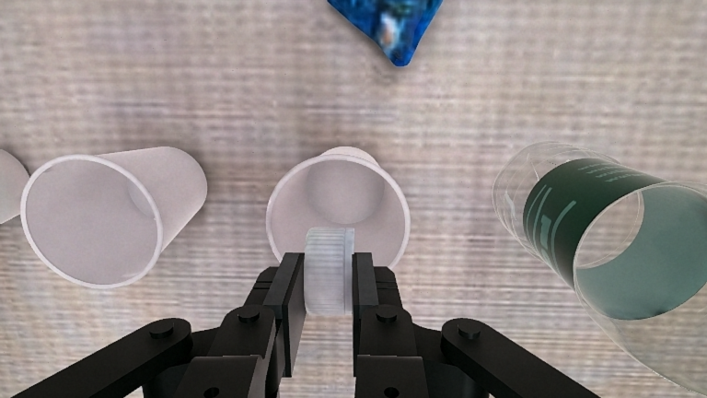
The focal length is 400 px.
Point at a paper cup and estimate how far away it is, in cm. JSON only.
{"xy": [131, 204], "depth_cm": 26.4}
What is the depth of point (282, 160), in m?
0.265
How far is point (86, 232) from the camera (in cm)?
22.6
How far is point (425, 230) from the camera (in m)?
0.276
